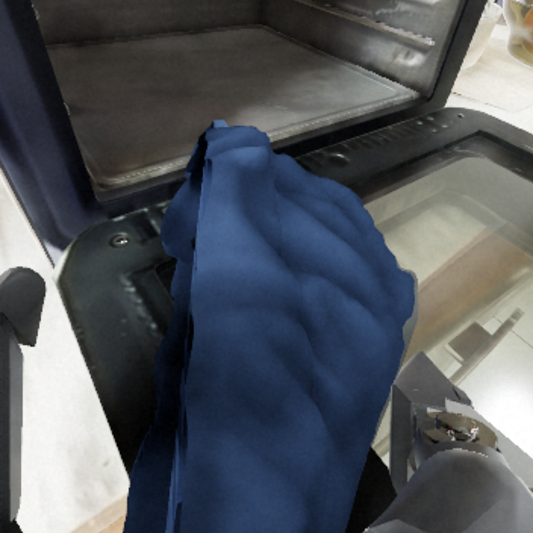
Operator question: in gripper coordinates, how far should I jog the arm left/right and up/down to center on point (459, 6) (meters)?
right: 0.143 m and up: 0.197 m
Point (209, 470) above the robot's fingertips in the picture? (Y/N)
N
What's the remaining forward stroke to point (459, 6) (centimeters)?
15.9 cm
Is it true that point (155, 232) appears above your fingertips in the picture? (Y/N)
Y
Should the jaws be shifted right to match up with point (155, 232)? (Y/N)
N
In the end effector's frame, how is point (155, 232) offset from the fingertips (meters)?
left: 0.041 m, up: 0.039 m and forward: 0.061 m
